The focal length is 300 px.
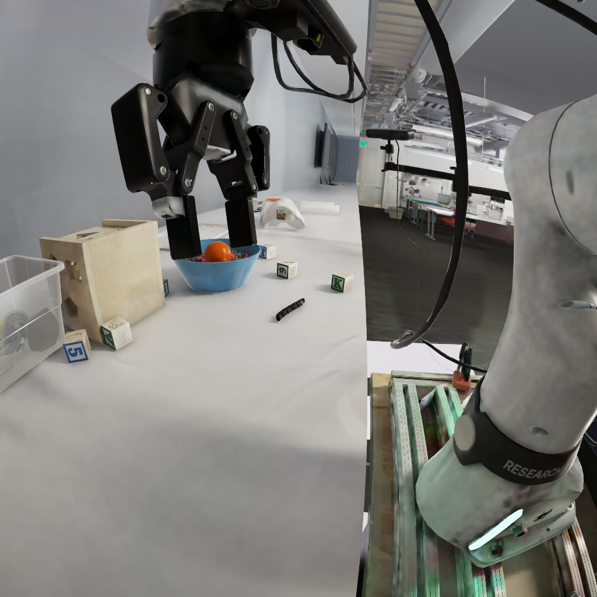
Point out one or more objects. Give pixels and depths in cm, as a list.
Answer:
- white bag (281, 218): 106.5 cm
- paper roll (323, 209): 148.9 cm
- letter block (344, 284): 54.9 cm

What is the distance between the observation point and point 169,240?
172 millimetres

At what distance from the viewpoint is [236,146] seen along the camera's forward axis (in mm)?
191

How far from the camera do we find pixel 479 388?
0.217 metres

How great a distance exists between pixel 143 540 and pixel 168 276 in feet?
1.718

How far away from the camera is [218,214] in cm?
137.5

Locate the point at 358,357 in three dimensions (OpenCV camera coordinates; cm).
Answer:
(7.6, 7.4, 36.9)

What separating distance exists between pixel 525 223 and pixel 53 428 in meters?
0.449

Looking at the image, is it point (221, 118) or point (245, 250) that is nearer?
point (221, 118)

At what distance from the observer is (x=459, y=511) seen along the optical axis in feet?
0.641

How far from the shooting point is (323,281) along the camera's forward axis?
23.81 inches

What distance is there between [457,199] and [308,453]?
0.722ft

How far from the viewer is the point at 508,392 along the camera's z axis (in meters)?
0.168

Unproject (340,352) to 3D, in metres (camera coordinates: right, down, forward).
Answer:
(0.054, 0.069, 0.377)

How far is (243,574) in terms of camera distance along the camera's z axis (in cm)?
13.0

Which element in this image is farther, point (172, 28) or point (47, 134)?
point (47, 134)

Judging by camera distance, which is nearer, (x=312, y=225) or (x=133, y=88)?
(x=133, y=88)

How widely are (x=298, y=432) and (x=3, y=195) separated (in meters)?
0.751
